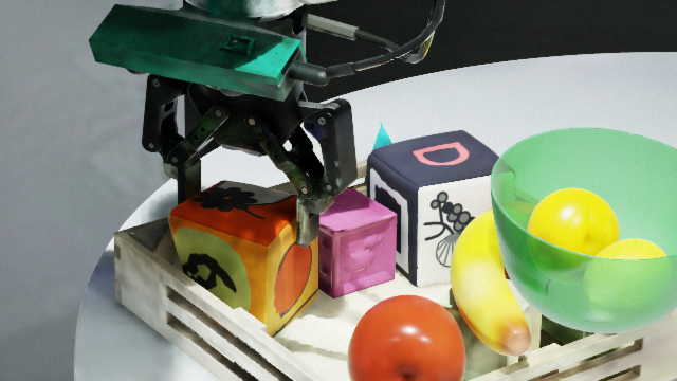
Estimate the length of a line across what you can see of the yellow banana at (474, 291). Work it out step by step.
Real size ~ 3.5 cm
Endpoints: (454, 298), (506, 282)
Size in the image = sqrt((506 - 454)**2 + (298 - 282)**2) = 54 px
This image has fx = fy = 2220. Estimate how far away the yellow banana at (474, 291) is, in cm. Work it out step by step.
Distance from the camera = focal length * real size / size in the image = 2220 * 3.5 / 54 = 143.9 cm
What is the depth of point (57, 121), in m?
2.423
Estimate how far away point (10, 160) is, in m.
2.381
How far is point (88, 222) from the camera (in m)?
2.516
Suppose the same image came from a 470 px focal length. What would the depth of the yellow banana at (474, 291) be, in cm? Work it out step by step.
Distance from the camera = focal length * real size / size in the image = 470 * 3.5 / 54 = 30.5 cm
